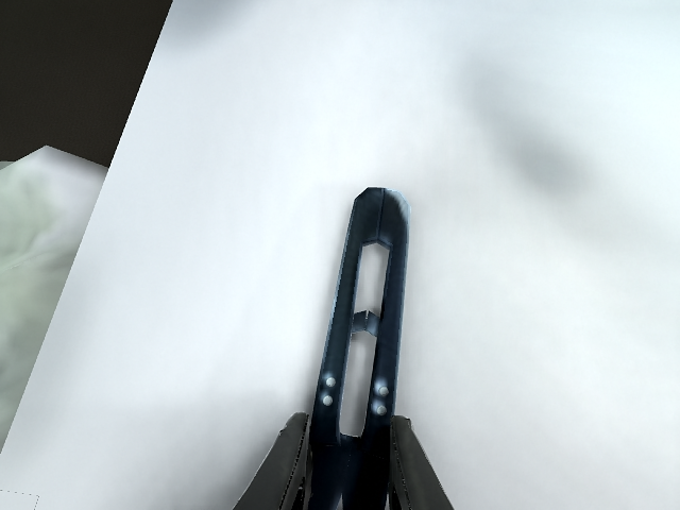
How much distance separates the camera from the black thread snips at [383, 223], in inches? Answer in JSON. -> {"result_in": 5}
The point at [306, 71] vs the point at [567, 352]: is the first one farther from the camera? Answer in JSON. -> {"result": true}
What's the as-the-crow-flies distance from the point at [500, 445] to the black thread snips at [383, 223], in inches? Answer in JSON. -> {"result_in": 3}
Say whether the point at [215, 249] is located less than 2 inches from the camera that shot this. Answer in JSON. -> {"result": false}
Along the viewing direction, how far away is the point at [589, 9], in inches? Answer in JSON. -> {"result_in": 6}
Depth to the point at [160, 330], please. Use inches. Answer in JSON. -> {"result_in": 5}
